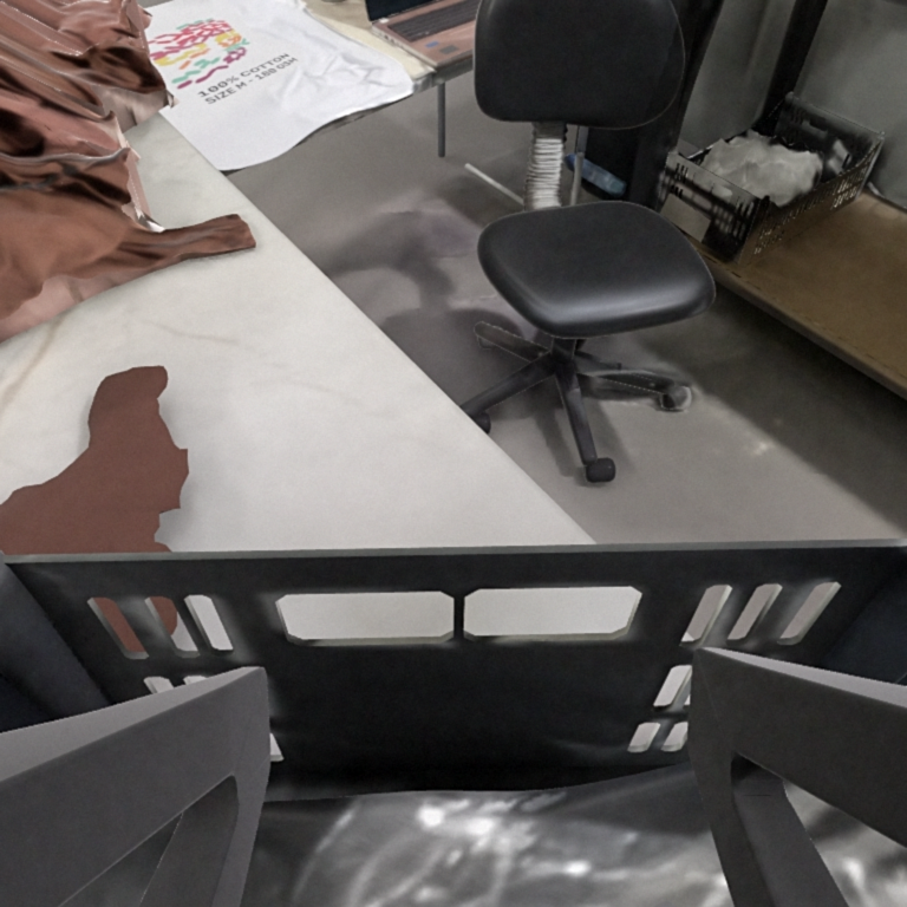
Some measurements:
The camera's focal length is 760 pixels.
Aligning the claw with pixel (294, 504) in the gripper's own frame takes 0.092 metres to the left and 0.068 metres down.
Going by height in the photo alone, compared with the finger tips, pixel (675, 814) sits lower.
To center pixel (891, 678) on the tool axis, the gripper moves 0.133 metres to the right and 0.067 metres down.
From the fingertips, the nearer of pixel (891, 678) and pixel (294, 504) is pixel (891, 678).
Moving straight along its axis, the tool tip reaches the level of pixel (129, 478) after 0.304 metres.
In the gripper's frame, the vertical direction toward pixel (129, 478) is down.
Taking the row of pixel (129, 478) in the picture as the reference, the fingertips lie below it.
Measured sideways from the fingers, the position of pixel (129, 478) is 0.176 metres to the left.
